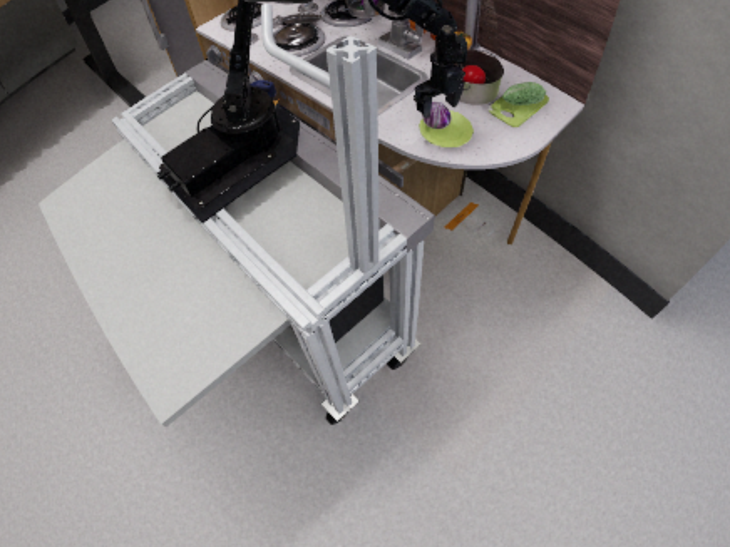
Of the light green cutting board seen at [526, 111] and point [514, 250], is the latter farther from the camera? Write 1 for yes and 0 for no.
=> 1
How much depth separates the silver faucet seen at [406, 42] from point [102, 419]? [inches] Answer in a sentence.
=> The range offset of point [102, 419] beyond the silver faucet seen at [406, 42] is 6.8 in.
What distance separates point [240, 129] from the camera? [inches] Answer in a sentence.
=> The camera sees point [240, 129] at a depth of 28.0 in.
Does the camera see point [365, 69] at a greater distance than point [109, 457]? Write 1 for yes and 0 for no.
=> 0
